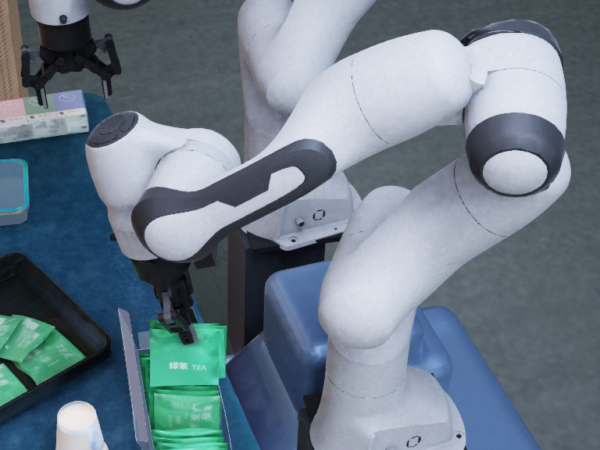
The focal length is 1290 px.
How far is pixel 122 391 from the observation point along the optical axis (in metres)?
1.910

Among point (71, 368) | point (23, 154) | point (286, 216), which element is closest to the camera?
point (71, 368)

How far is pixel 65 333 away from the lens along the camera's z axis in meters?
1.991

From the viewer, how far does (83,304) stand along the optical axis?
2.044 m

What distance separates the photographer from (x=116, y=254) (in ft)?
7.004

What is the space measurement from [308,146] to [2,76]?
172.0 cm

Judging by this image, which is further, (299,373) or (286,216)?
(286,216)

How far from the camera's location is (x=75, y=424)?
1714mm

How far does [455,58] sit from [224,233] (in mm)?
325

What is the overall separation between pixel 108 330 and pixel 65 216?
0.286 m

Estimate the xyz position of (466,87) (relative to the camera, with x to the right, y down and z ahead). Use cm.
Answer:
(17.5, -14.5, 136.0)

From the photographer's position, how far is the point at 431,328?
2.106 meters

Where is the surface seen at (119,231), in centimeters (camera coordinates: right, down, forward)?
(-22.2, 0.8, 158.6)

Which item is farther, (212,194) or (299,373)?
(299,373)

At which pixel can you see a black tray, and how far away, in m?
(45, 302), 2.039 m

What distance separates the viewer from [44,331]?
77.61 inches

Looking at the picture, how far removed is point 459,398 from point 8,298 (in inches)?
33.96

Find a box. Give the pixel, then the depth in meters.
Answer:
(137, 397), 1.672 meters

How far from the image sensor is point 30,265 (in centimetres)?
205.8

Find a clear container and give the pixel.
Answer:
[4,219]
